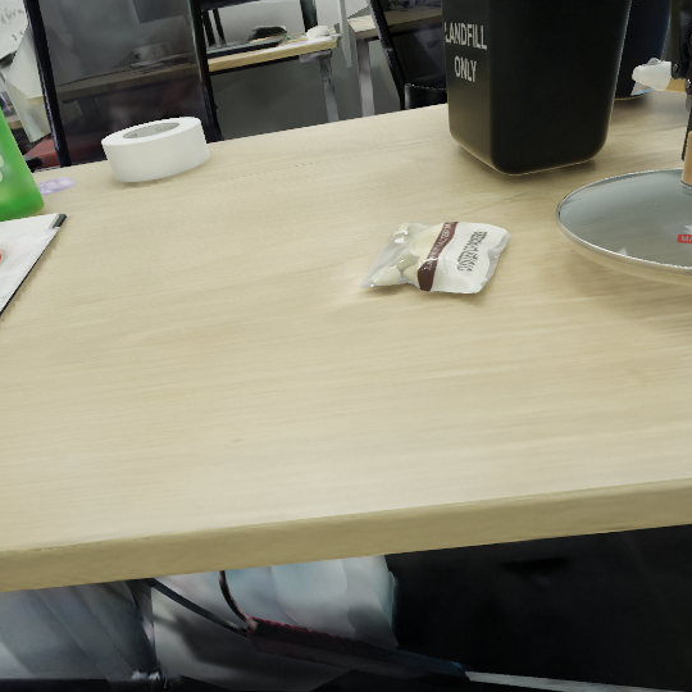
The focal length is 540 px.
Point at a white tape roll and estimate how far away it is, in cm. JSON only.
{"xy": [151, 154], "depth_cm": 69.0}
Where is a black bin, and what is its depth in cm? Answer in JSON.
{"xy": [510, 17], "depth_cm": 42.2}
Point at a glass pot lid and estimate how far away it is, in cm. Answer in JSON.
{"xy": [638, 230], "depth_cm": 30.4}
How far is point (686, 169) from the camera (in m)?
0.317
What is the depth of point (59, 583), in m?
0.244
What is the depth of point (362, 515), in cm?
22.0
